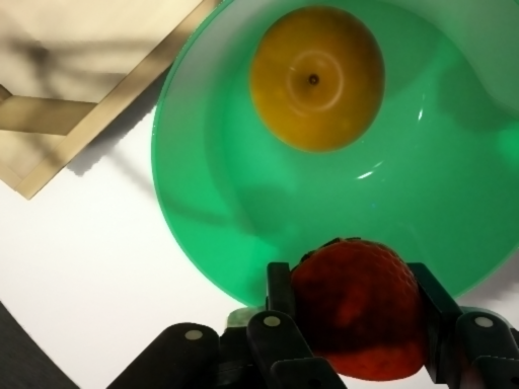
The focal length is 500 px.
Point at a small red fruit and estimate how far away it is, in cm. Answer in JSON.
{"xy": [371, 332], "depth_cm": 13.6}
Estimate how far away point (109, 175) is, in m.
0.28
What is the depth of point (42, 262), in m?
0.31
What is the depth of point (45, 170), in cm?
22.2
